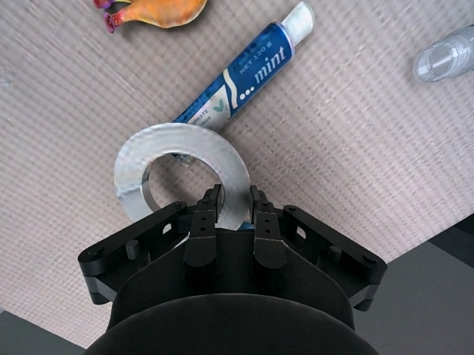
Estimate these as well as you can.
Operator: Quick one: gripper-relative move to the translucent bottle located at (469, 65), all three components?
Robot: right by 20.6 cm, up by 11.6 cm and forward by 2.0 cm
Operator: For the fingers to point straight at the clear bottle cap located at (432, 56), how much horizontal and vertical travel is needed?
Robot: right by 18.4 cm and up by 12.7 cm
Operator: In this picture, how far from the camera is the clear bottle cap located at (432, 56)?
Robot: about 14.8 cm
